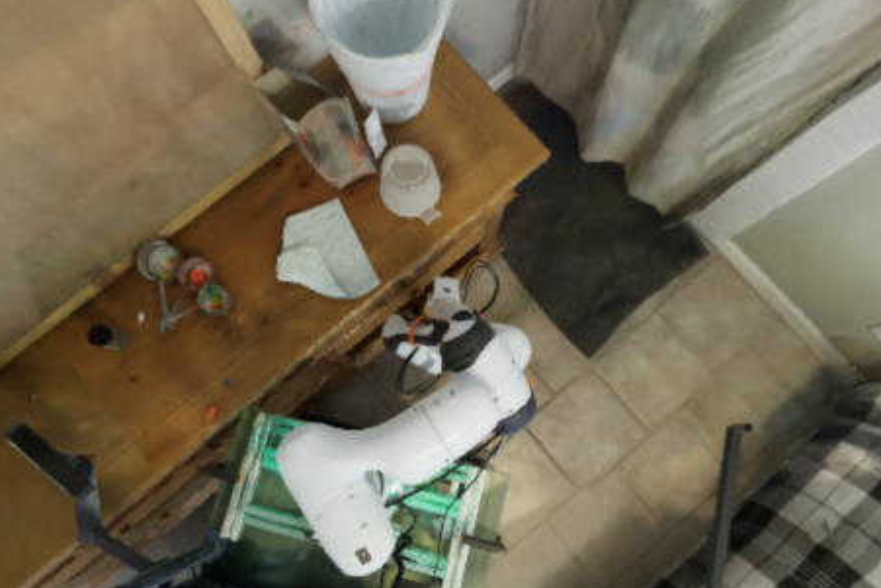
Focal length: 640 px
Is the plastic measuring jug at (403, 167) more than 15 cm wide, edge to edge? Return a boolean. False
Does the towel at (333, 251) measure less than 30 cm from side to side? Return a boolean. True
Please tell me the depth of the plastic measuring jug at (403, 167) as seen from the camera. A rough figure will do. 127 cm.
